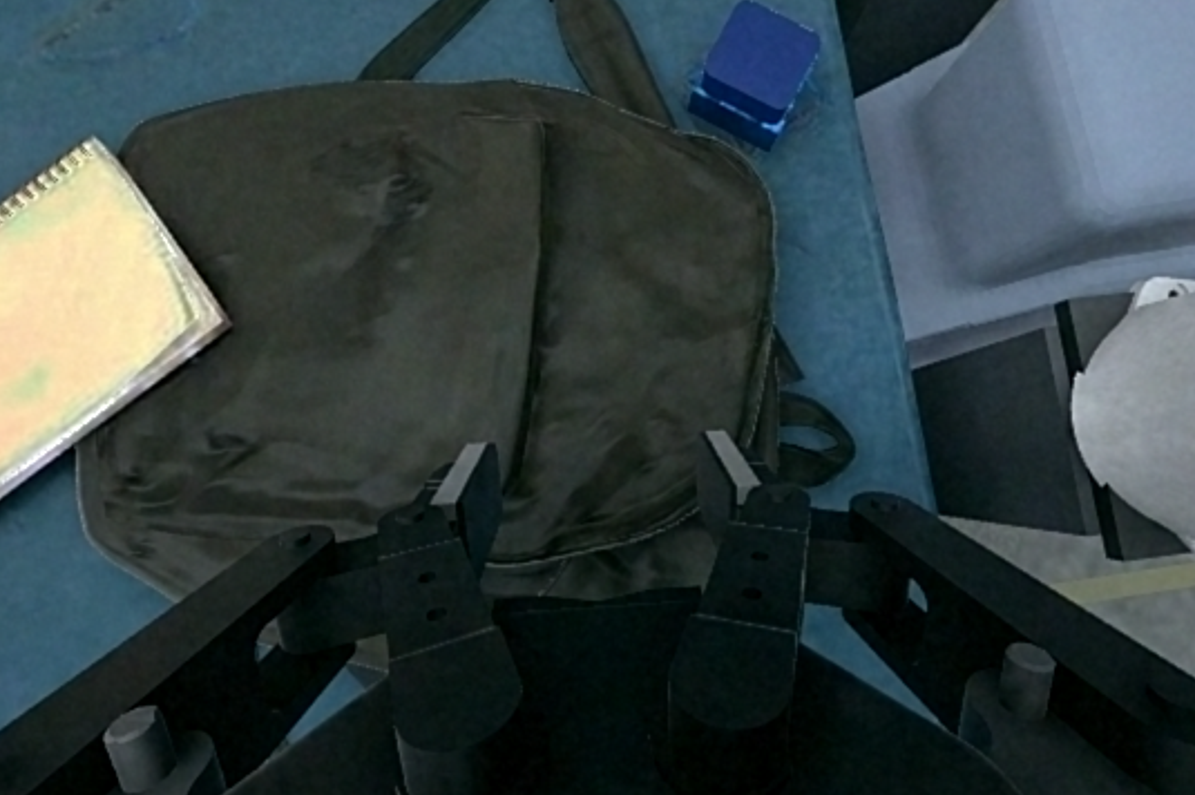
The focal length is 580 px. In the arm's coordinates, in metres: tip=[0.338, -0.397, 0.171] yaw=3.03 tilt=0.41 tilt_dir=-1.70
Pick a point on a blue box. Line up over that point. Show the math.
Blue box: pixel (751, 59)
Going straight down, the gripper lands at: (602, 471)
Error right in the image ≈ 0.105 m
Error up in the image ≈ 0.247 m
Image right, in the arm's axes = (cos(yaw), sin(yaw)) = (cos(3.03), sin(3.03)) = (-0.994, 0.111)
Image up, in the arm's axes = (-sin(yaw), cos(yaw)) = (-0.111, -0.994)
Move = error right × image right + error up × image up = 0.105 × (-0.994, 0.111) + 0.247 × (-0.111, -0.994) = (-0.132, -0.234) m
Goal = tip + move = (0.338, -0.397) + (-0.132, -0.234) = (0.206, -0.631) m
Length of the move = √((-0.132)² + (-0.234)²) = 0.269 m
Lined up before the move (within 0.02 m)? 0.269 ≥ 0.02, so no
